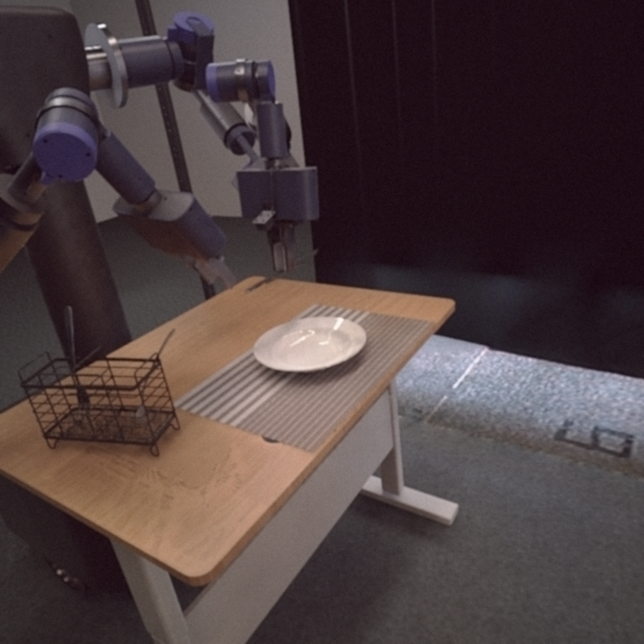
Input: I need to know which of the black wire utensil basket near x=75, y=386 and the white plate near x=296, y=344 is farther from the camera.
Output: white plate
Input: How far away does the spot at pixel x=558, y=309 sit from the point where this was shot in centimetres? Digits only.
Output: 194.6
Input: What is the direct line distance between the white plate near x=296, y=344 and the black wire utensil basket near x=75, y=386 in centimetres? Digits only.
Output: 41.8
Input: Next: the spot at pixel x=485, y=55 or the spot at pixel x=87, y=331, which is closer to the camera?
Output: spot at pixel x=87, y=331
Input: Please tell me the depth of the spot at pixel x=445, y=186 as seen from the camera. Give it in centimetres. Digits only.
Output: 205.2
Input: From this vantage point, how far off is the spot at pixel x=291, y=639 in centimetres? Digits only.
Output: 114.9
Input: How far is the spot at pixel x=128, y=340 from where the picture was taken in centimetres? Digits only.
Output: 128.4
